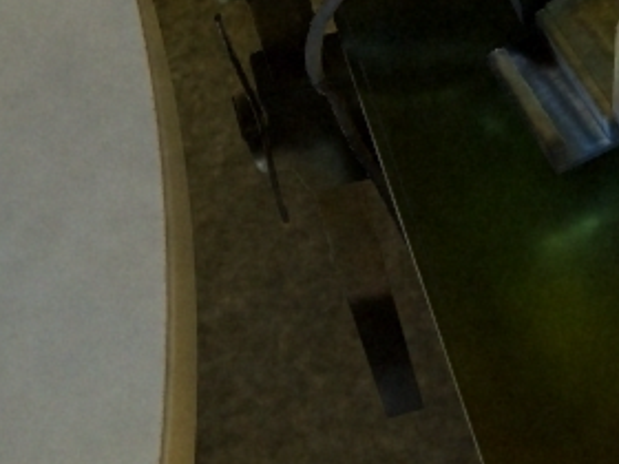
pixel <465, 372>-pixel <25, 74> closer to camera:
pixel <465, 372>
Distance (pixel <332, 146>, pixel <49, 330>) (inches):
5
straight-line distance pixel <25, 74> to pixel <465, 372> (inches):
8
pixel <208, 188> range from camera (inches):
53
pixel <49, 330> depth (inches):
18
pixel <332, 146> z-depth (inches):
20
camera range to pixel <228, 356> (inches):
49
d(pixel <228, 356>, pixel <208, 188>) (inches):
7
